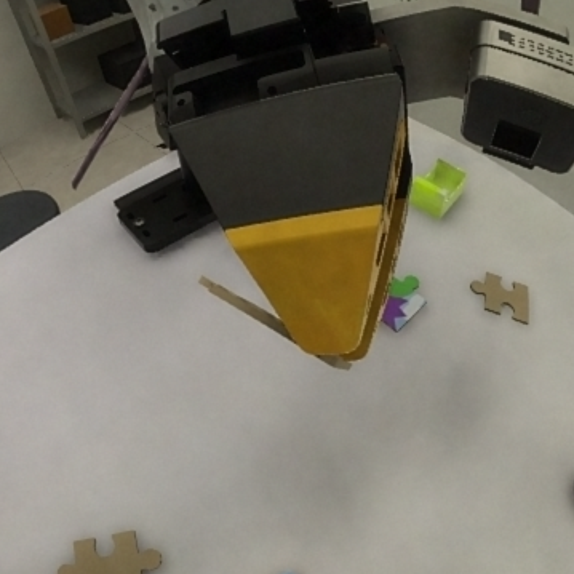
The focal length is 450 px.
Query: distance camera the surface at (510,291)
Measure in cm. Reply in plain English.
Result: The distance between the camera and the surface at (510,291) comes out to 36.8 centimeters.
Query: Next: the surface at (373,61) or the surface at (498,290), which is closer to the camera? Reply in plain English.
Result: Comparing how far the surface at (373,61) and the surface at (498,290) are from the camera, the nearer is the surface at (373,61).
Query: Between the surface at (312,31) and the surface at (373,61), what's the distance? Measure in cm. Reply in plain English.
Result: The surface at (373,61) lies at a distance from the surface at (312,31) of about 3.0 centimeters.
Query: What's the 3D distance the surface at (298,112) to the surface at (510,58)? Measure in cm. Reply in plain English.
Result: The actual distance between the surface at (298,112) and the surface at (510,58) is close to 6.9 centimeters.
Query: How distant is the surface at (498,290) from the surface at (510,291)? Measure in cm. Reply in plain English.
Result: The distance from the surface at (510,291) to the surface at (498,290) is 1.3 centimeters.
